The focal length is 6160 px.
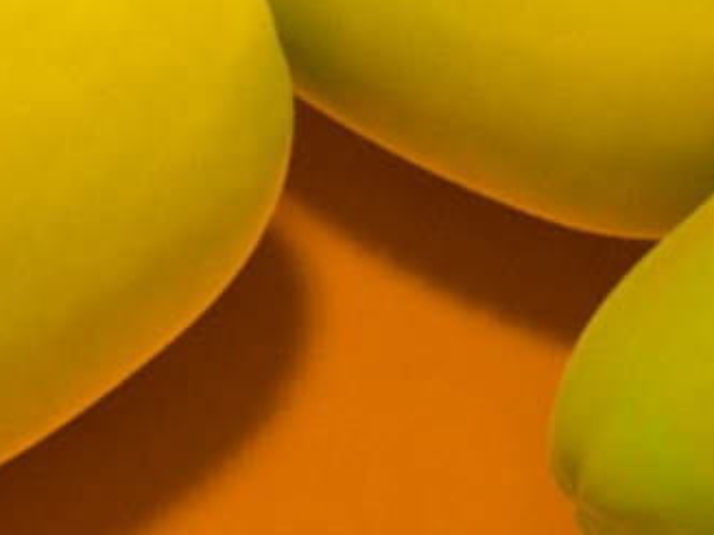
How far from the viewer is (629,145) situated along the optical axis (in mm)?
837

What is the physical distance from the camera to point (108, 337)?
0.83m

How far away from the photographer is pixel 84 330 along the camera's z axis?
822 mm

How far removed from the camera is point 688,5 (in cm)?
82.9

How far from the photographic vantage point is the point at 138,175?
0.82 m

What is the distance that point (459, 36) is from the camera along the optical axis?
0.84 m

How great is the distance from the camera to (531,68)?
836 millimetres

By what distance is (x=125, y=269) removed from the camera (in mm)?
822

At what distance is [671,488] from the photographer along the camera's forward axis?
794mm
